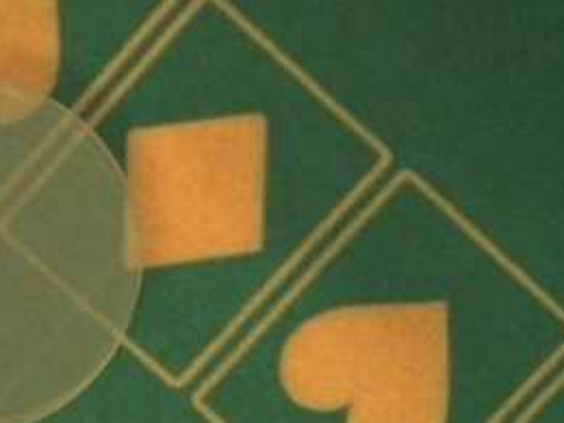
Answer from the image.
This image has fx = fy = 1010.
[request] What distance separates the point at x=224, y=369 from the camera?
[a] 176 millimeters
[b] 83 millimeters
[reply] [a]
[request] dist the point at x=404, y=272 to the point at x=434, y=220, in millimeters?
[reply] 10 millimeters.
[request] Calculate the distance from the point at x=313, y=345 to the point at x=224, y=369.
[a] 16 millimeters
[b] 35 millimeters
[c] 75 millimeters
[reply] [a]
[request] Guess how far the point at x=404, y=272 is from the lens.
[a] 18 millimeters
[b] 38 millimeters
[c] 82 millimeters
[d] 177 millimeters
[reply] [d]
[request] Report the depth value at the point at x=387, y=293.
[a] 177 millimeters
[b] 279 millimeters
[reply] [a]
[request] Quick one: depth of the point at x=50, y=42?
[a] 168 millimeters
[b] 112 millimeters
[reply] [a]
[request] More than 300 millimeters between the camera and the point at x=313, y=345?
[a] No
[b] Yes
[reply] [a]
